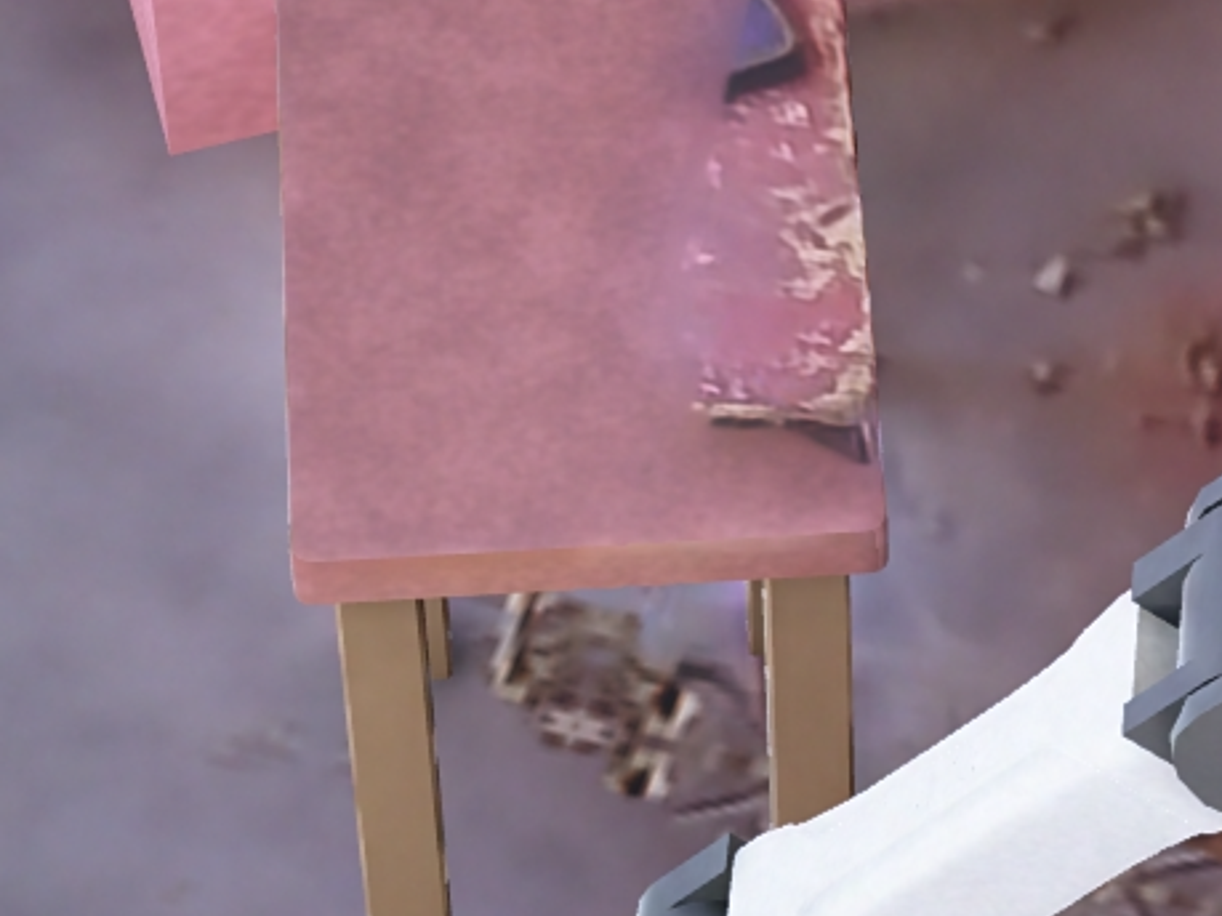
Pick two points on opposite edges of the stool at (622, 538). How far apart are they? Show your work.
Actual span: about 22.0 cm
Opposite edges: (290, 557), (889, 524)
Span in pixels = sqrt((889 - 290)^2 + (557 - 524)^2) = 600 px
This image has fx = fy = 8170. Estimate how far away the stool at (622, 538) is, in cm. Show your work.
Depth = focal length * actual span / span in pixels = 8170 * 22.0 / 600 = 299.6 cm
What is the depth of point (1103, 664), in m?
2.45
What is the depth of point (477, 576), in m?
3.01
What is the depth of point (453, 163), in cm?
311.5
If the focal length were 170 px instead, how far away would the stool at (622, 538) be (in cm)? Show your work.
Depth = focal length * actual span / span in pixels = 170 * 22.0 / 600 = 6.2 cm
